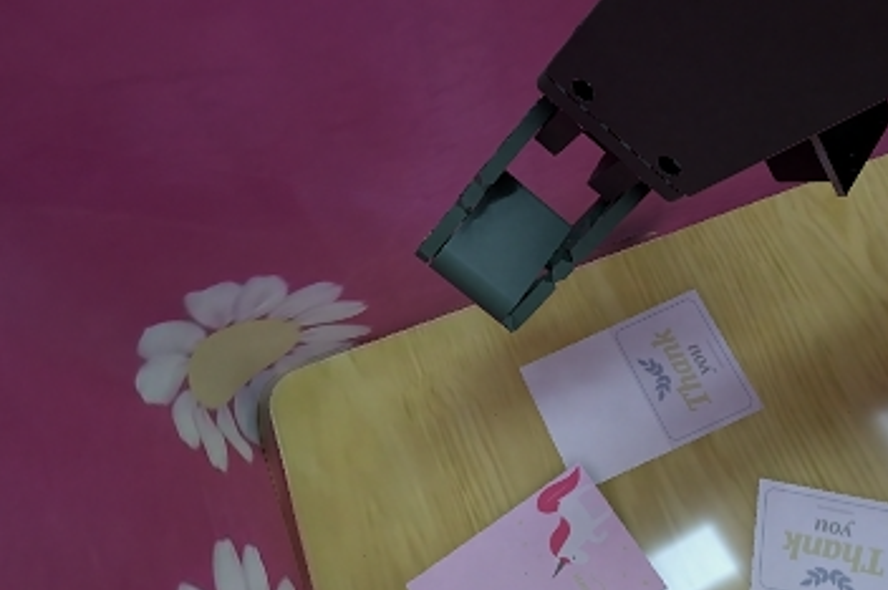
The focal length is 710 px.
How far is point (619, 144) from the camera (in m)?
0.146
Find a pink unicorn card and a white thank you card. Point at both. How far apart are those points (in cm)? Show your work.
Pink unicorn card: pixel (518, 566), depth ~ 46.4 cm
White thank you card: pixel (634, 404), depth ~ 49.3 cm
Offset across the image ~ 13.1 cm
Depth offset = 49.3 - 46.4 = 2.9 cm
Straight-line distance = sqrt(offset across the image**2 + depth offset**2) = sqrt(13.1**2 + 2.9**2) = 13.4 cm
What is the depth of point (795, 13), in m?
0.097
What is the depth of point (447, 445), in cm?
49.7
